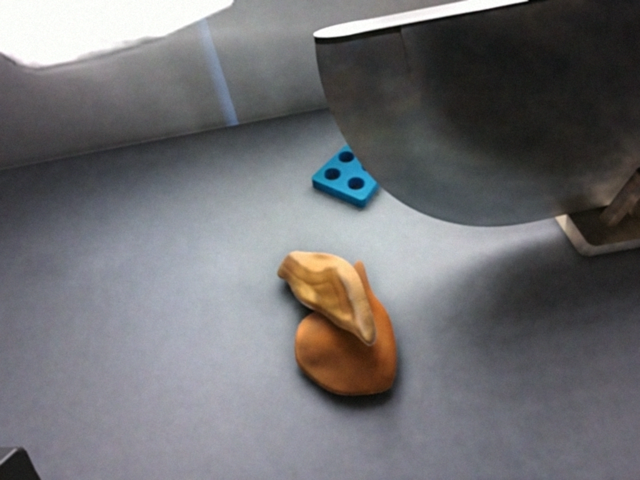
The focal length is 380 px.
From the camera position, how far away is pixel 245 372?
0.643 feet

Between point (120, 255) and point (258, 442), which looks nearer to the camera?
point (258, 442)

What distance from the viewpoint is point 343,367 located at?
0.596 feet

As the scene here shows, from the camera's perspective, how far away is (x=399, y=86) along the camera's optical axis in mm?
132

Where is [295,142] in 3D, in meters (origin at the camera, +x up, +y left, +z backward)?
(0.077, 0.020, -0.304)

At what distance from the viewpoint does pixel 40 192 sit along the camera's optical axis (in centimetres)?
28.9

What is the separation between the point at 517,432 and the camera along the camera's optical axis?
17.1cm

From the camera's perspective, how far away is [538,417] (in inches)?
6.87

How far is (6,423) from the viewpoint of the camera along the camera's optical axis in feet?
0.619

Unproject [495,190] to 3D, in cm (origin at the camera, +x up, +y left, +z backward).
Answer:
(2.5, -8.7, -19.0)

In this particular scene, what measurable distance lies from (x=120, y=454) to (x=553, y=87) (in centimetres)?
24.2

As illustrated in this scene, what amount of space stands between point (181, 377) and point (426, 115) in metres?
0.170

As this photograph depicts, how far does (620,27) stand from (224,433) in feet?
0.742

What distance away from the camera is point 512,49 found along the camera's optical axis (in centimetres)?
13.0

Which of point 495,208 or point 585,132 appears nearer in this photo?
point 585,132

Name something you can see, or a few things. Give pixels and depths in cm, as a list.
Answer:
- blue block [362,179]: 26.2 cm

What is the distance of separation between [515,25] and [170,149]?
262 millimetres
